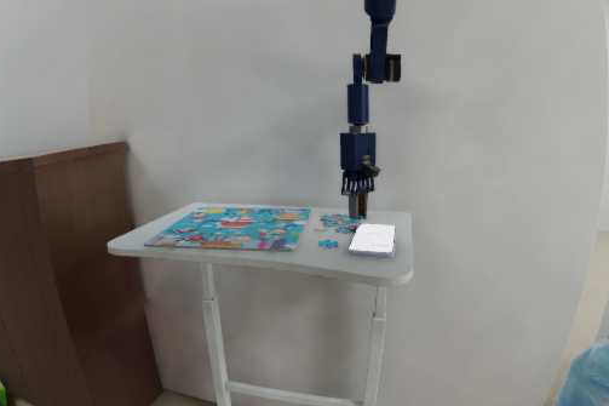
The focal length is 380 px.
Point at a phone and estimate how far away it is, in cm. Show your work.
Location: (366, 244)
Edge pixels: (351, 238), (394, 242)
Apparent size = √((394 - 351)² + (242 - 238)²) = 43 px
Actual size ≈ 8.0 cm
Distance = focal length × actual size / apparent size = 380 × 8.0 / 43 = 70.7 cm
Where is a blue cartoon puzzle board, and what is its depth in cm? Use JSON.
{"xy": [191, 233], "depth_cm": 77.4}
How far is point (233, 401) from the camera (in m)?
1.289
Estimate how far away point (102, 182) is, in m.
1.032
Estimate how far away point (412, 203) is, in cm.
89.2
